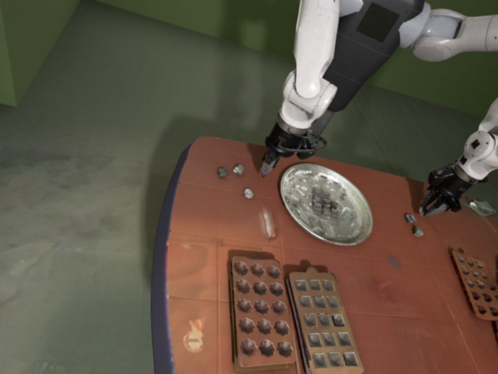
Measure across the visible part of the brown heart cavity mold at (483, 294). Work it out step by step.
Actual span: about 22.0 cm
Edges: (465, 250), (495, 320)
Span in pixels = sqrt((495 - 465)^2 + (320 - 250)^2) = 76 px
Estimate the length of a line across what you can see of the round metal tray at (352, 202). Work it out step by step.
Actual span: about 28.8 cm
Edges: (282, 175), (370, 234)
Span in pixels = sqrt((370 - 282)^2 + (234 - 175)^2) = 106 px
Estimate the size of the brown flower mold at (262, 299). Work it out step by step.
Actual span: about 20.9 cm
Edges: (259, 258), (267, 364)
Span in pixels = sqrt((267 - 259)^2 + (364 - 258)^2) = 106 px
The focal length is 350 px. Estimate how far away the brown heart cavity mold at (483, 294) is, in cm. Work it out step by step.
Distance from the camera = focal length * actual span / span in pixels = 350 * 22.0 / 76 = 101.3 cm
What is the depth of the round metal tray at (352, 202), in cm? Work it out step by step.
Distance from the camera = focal length * actual span / span in pixels = 350 * 28.8 / 106 = 95.1 cm
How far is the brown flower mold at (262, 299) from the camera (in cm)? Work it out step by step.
Distance from the camera = focal length * actual span / span in pixels = 350 * 20.9 / 106 = 69.0 cm
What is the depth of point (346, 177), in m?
1.116
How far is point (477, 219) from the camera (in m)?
1.218
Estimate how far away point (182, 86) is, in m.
2.510
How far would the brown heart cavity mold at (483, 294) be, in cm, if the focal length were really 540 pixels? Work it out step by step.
Distance from the camera = focal length * actual span / span in pixels = 540 * 22.0 / 76 = 156.3 cm
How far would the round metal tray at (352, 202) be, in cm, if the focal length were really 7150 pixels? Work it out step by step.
Distance from the camera = focal length * actual span / span in pixels = 7150 * 28.8 / 106 = 1942.6 cm
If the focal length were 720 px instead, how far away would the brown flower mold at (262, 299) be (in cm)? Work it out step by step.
Distance from the camera = focal length * actual span / span in pixels = 720 * 20.9 / 106 = 142.0 cm
